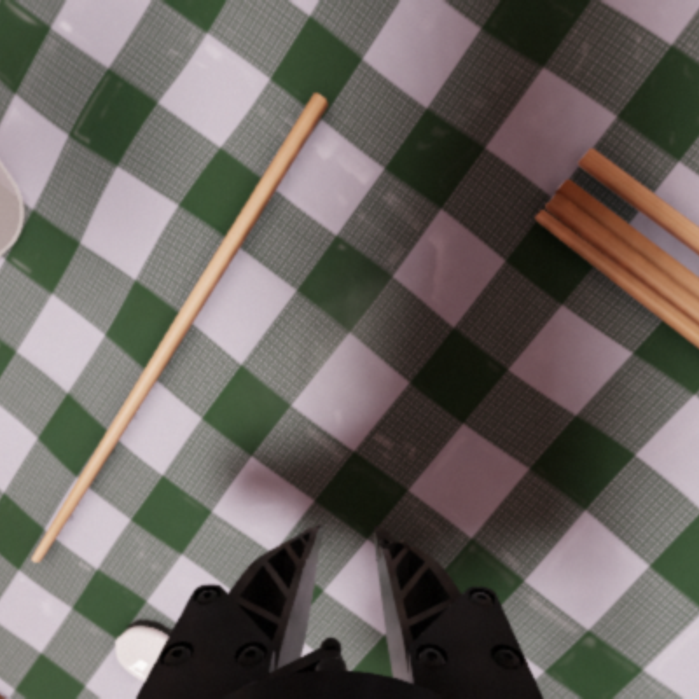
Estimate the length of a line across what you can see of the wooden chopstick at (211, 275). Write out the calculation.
Actual span ~ 24.0 cm
Endpoints: (33, 562), (323, 96)
Span in the image = sqrt((323 - 33)**2 + (562 - 96)**2) = 549 px
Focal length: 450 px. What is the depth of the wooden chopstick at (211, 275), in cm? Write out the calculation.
Depth = focal length * actual span / span in the image = 450 * 24.0 / 549 = 19.7 cm
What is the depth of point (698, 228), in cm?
15.7
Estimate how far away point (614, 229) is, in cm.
16.1
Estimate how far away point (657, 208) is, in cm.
15.8
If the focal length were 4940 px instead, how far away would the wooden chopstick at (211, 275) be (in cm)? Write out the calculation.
Depth = focal length * actual span / span in the image = 4940 * 24.0 / 549 = 216.0 cm
